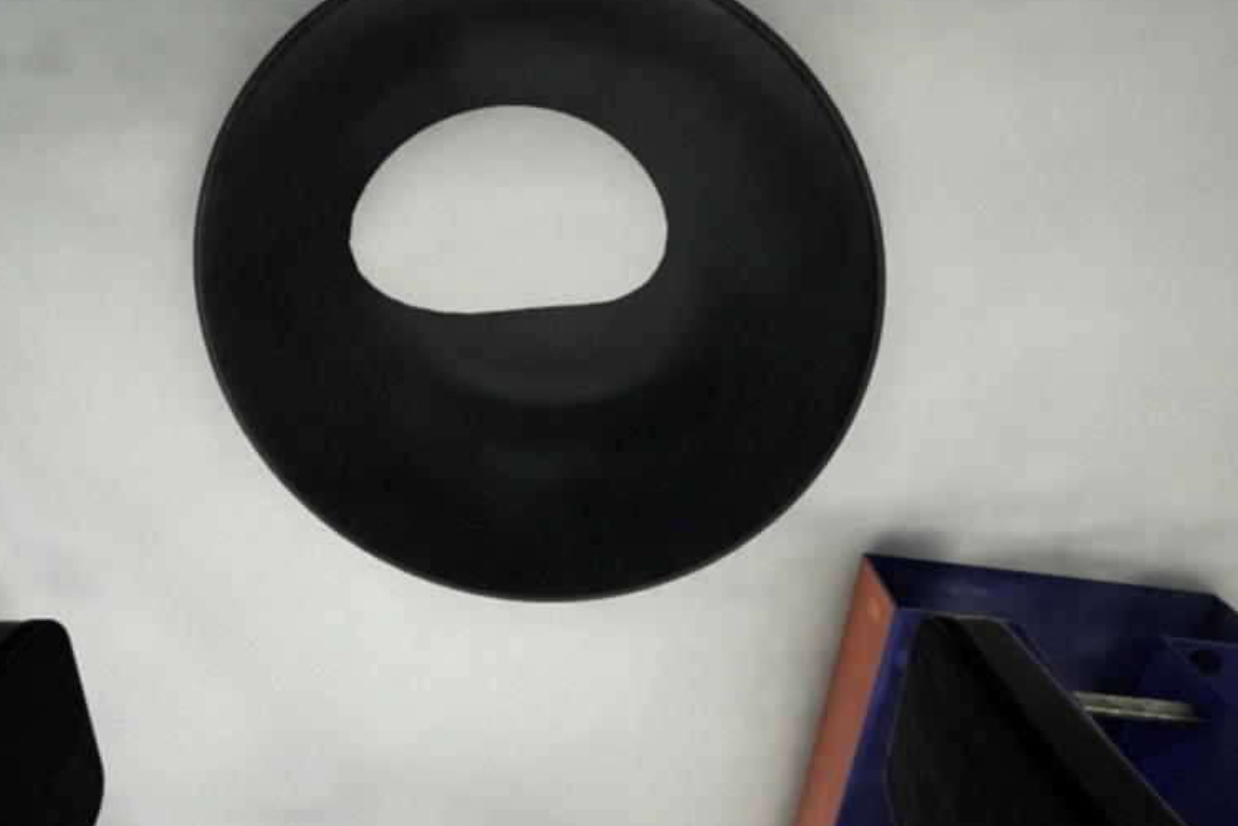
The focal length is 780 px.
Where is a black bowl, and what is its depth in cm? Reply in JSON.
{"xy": [535, 442], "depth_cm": 26.3}
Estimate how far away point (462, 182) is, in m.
0.240
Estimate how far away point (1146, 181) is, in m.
0.234
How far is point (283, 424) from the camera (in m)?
0.224
